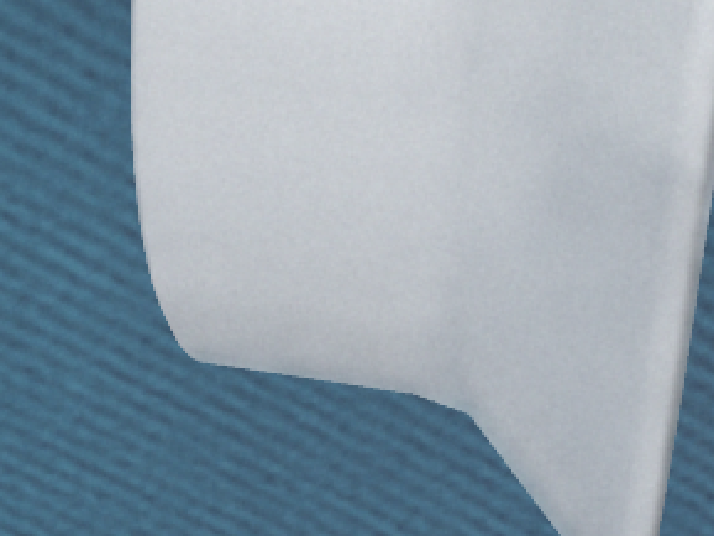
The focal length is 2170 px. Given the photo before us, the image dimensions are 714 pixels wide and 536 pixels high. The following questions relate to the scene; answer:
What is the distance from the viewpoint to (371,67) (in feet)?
0.293

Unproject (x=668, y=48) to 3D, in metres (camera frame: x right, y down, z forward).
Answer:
(0.011, -0.008, 0.078)

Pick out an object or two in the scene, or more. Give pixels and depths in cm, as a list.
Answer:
- white dish (445, 58): 8.8 cm

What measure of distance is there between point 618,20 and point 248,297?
0.026 metres

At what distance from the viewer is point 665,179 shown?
3.16 inches

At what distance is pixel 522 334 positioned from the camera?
3.66 inches

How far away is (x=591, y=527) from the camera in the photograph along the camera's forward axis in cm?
9.6

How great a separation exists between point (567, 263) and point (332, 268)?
12 millimetres

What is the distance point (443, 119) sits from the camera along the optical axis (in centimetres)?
8.9

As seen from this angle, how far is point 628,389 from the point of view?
90 millimetres

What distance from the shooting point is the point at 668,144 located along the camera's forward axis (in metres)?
0.079

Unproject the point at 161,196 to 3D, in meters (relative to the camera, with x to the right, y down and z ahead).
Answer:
(-0.009, -0.003, 0.095)

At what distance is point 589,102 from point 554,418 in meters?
0.018

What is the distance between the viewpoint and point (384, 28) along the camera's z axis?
3.48 inches
